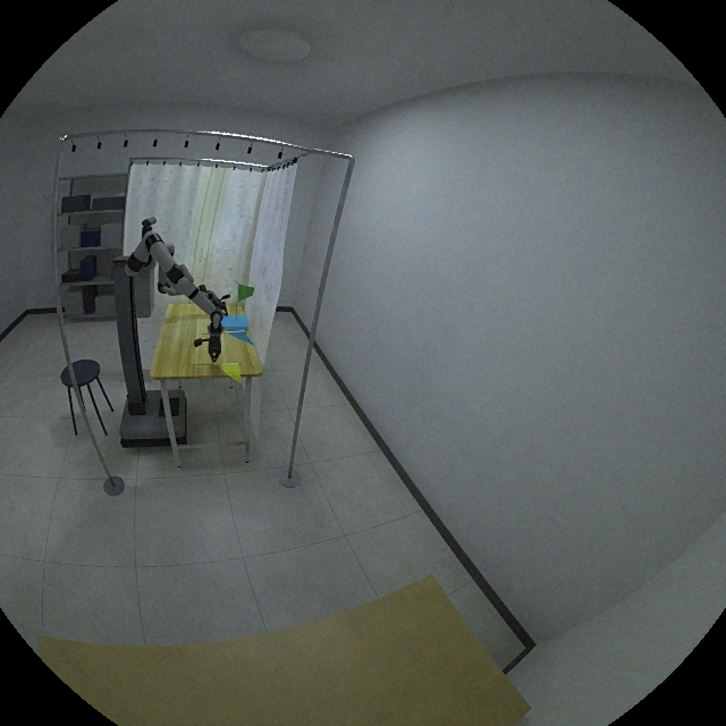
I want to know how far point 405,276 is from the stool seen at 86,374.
Somewhere around 2.29m.

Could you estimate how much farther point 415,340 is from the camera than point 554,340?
My estimate is 0.83m.

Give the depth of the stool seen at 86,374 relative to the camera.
That's 1.39m.

